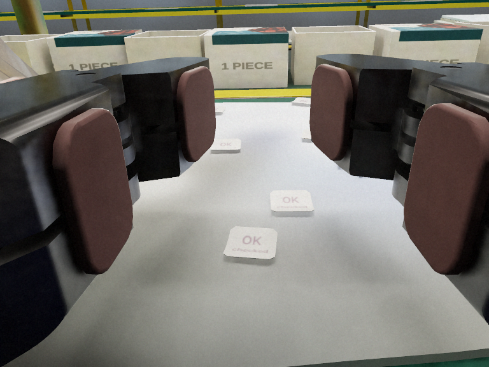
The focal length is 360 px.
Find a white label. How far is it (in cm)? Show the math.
Location: (293, 202)
Edge pixels: (270, 201), (311, 200)
Apparent span = √((311 − 270)² + (201 − 200)²) = 41 px
True span ≈ 2.0 cm
Depth = focal length × true span ÷ apparent span = 360 × 2.0 ÷ 41 = 17.6 cm
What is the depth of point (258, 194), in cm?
18.8
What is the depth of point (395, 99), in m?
0.100
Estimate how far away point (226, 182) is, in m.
0.202
